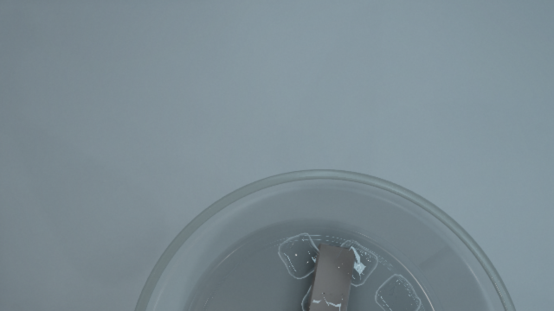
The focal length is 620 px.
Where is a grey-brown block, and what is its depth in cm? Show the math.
Location: (325, 269)
Opposite edges: (313, 273), (350, 279)
Span in pixels = √((350 − 313)² + (279 − 273)²) = 37 px
Real span ≈ 1.8 cm
Distance from the camera = focal length × real span / span in pixels = 620 × 1.8 / 37 = 30.2 cm
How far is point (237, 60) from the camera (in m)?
0.350
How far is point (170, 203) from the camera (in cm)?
32.7
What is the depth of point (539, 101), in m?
0.344
